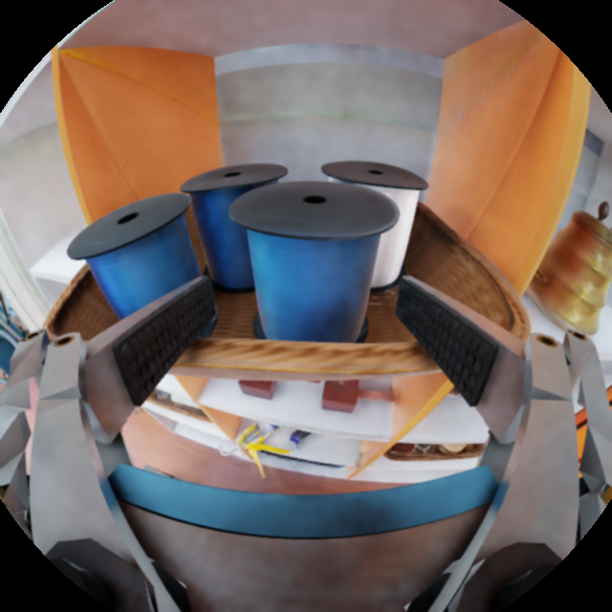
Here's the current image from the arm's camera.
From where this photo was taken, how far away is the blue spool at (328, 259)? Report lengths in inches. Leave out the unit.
4.3
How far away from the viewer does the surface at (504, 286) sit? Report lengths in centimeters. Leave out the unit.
13.8
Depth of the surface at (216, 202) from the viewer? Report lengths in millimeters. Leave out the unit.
163
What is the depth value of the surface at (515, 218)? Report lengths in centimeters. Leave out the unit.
13.4
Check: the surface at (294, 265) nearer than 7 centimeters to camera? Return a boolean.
False
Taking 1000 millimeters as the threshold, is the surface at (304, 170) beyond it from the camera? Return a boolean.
False
